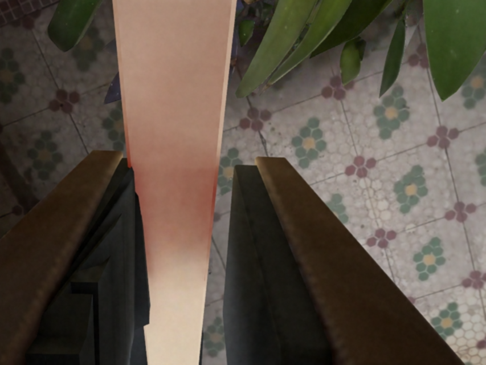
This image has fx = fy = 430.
fingertips to the green leafy potted plant near <448, 28>: 28.3cm
